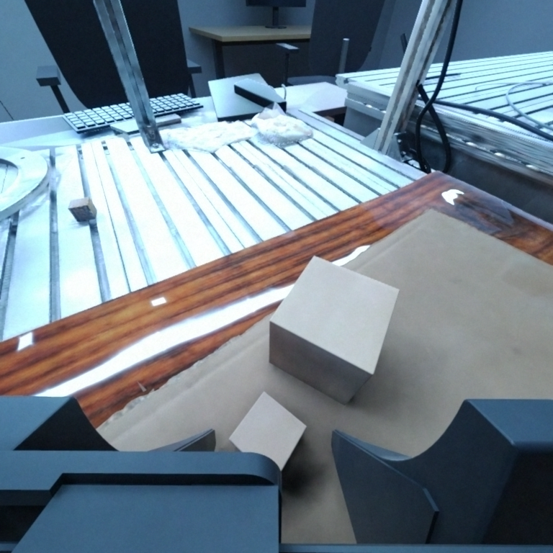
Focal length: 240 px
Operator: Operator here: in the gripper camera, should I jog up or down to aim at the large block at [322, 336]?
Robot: up
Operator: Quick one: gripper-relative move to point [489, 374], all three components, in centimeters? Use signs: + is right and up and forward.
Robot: [+15.5, +0.9, +4.0]
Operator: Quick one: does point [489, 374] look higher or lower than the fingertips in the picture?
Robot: higher
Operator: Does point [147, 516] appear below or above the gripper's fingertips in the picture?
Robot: below
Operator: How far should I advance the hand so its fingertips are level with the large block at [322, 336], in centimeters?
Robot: 0.7
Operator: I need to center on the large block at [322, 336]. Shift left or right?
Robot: right
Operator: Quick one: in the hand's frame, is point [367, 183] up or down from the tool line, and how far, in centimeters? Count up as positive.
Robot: +15.3
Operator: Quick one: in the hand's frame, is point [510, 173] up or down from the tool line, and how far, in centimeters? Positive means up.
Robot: +16.4
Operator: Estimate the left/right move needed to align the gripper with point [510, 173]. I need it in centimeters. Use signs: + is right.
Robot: +32.6
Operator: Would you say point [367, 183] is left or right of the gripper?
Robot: right
